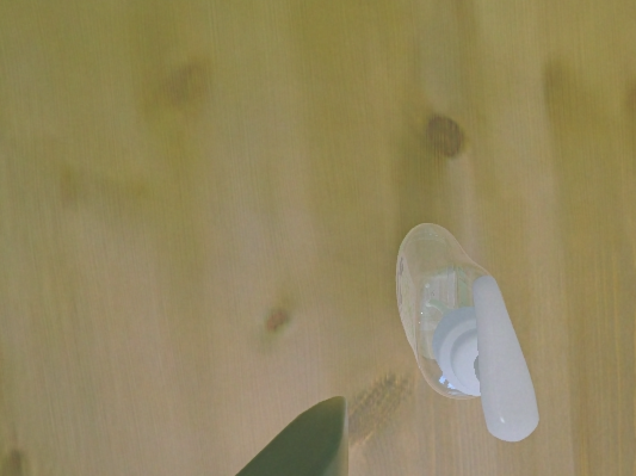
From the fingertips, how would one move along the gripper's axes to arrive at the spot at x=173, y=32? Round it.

Left: 6 inches / up: 6 inches / forward: 8 inches

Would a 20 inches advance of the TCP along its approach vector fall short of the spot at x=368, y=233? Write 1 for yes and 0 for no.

0

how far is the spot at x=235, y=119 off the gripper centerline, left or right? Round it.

Left: 4 inches

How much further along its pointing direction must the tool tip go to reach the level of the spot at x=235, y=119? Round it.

Roughly 8 inches

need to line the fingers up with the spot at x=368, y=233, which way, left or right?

Left

